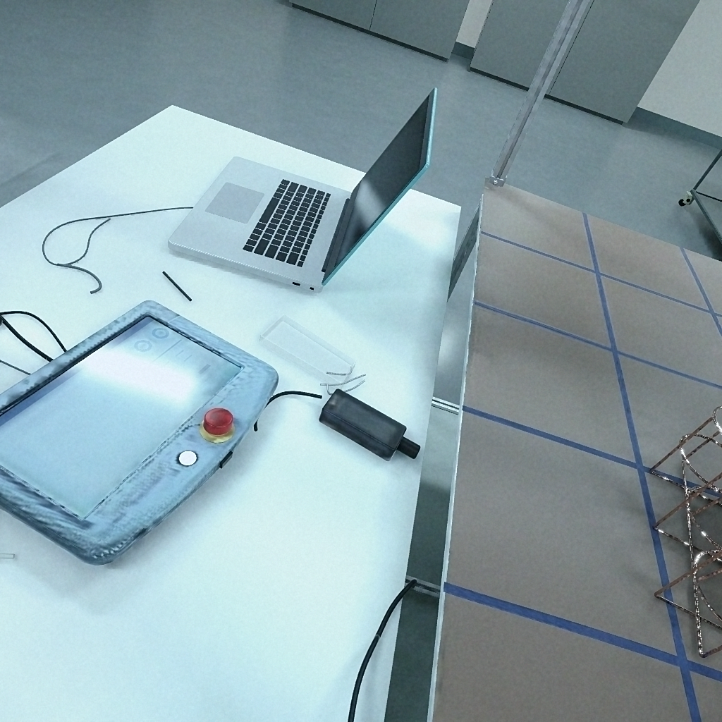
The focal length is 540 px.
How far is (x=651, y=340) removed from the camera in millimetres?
916

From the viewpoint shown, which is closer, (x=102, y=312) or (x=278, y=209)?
(x=102, y=312)

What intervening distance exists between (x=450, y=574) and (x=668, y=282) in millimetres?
866

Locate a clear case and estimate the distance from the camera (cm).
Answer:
[321,351], 80.2 cm

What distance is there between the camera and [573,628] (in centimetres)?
51.0

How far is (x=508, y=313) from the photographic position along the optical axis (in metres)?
0.86

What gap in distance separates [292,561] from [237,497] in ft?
0.31

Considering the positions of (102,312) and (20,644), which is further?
(102,312)

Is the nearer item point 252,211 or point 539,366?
point 539,366

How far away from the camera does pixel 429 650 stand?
116.2 cm

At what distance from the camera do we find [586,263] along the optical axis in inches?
41.57

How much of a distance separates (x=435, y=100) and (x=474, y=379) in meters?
0.52

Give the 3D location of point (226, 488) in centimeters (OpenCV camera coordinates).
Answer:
(-15.2, 14.5, 60.9)

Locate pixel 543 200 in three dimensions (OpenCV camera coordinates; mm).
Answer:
(414, -363, 1216)

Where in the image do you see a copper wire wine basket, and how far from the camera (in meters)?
(685, 503), 0.580 meters

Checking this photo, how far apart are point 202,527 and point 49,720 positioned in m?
0.20

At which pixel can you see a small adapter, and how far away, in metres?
(356, 414), 0.700 metres

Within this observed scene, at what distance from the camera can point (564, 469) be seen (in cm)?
65.1

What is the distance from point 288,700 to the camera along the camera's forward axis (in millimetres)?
480

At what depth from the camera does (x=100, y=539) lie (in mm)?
499
